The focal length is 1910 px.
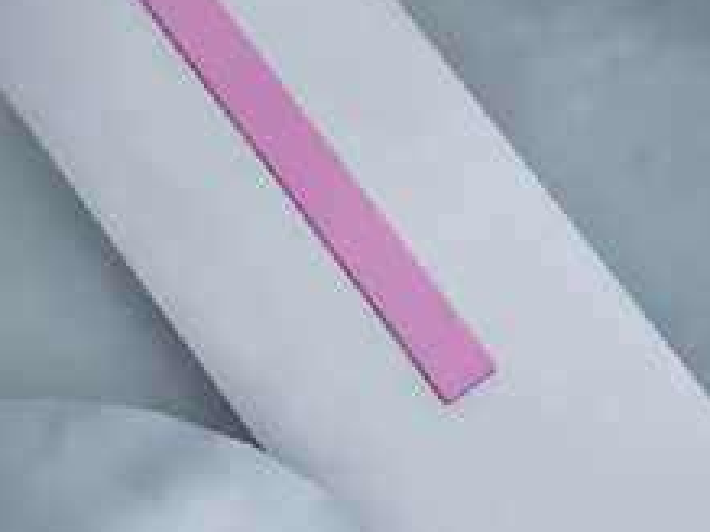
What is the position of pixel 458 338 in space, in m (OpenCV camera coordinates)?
(0.008, 0.005, 0.142)

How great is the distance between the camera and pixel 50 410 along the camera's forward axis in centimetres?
13.3

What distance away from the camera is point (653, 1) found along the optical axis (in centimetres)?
15.9

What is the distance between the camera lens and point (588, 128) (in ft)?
0.51

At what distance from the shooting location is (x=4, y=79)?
0.488 feet

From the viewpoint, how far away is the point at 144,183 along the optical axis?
0.15 m

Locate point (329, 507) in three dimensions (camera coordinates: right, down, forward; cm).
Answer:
(-0.2, 1.7, 13.7)

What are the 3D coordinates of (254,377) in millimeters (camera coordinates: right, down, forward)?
(-8, 8, 143)

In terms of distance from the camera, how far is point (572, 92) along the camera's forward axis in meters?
0.16

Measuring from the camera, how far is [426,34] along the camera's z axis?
15.7cm

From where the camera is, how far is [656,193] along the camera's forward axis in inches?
6.07

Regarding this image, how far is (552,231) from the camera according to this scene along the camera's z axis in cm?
14.8
